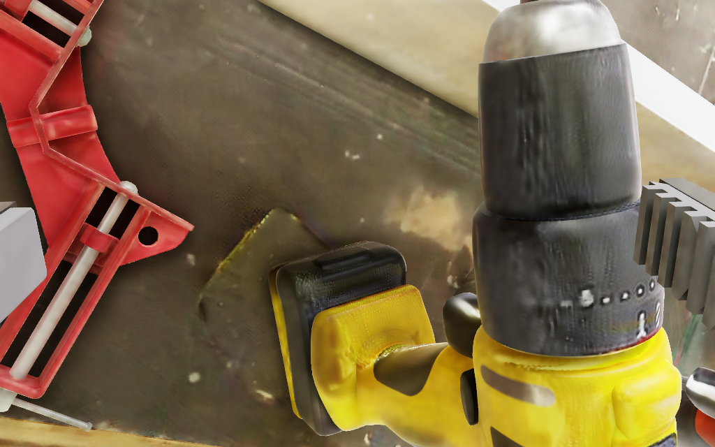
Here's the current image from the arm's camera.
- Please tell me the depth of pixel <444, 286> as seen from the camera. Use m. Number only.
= 0.39
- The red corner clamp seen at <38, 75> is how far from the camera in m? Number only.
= 0.26
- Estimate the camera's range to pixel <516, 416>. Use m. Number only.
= 0.18
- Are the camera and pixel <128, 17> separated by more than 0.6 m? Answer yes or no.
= no
